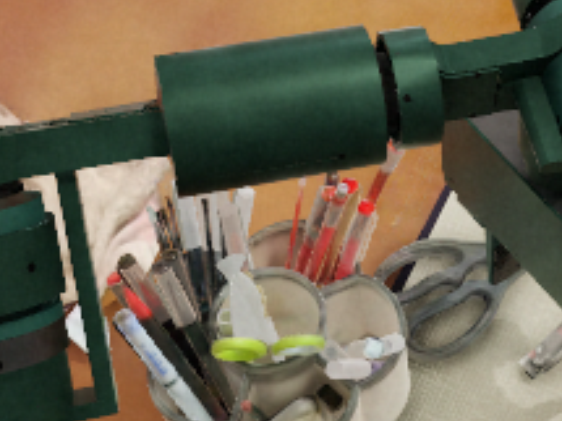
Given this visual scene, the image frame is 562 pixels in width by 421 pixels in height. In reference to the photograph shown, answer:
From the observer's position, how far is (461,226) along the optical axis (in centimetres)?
104.1

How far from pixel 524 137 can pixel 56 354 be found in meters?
0.260

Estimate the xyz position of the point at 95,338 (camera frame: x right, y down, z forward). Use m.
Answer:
(-0.076, 0.053, 0.641)

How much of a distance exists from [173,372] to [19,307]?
0.996ft

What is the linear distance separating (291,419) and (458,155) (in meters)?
0.190

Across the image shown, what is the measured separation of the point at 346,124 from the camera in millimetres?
622

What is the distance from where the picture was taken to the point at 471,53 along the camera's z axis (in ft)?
2.101

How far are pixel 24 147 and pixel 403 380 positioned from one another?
1.280 ft

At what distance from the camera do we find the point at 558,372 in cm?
97.6

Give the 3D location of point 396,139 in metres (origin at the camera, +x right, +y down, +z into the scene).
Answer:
(0.049, -0.030, 0.660)

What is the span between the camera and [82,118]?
0.622 m

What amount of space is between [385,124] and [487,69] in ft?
0.168

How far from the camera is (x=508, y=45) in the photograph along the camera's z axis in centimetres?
64.1

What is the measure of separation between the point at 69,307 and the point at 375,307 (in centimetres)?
20.9

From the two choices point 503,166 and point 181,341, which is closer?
point 503,166

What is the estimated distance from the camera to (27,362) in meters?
0.624

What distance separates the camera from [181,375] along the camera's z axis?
915mm

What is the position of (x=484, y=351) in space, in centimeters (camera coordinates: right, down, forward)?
(13.2, 9.1, 98.9)

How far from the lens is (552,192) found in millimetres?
780
